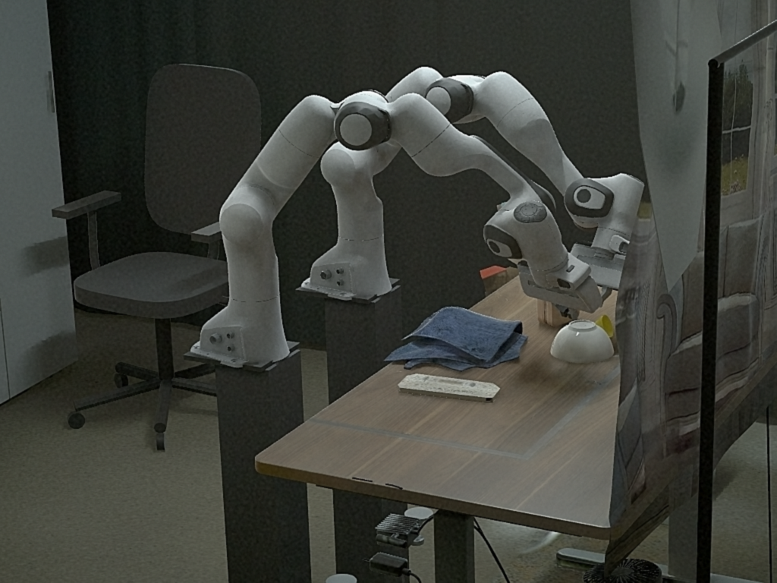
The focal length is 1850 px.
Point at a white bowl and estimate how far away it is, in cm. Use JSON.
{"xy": [570, 342], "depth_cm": 402.9}
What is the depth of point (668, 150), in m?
3.08
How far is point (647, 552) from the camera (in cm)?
506.8
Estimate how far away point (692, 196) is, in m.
3.23
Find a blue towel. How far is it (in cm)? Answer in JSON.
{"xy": [476, 339], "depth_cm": 407.2}
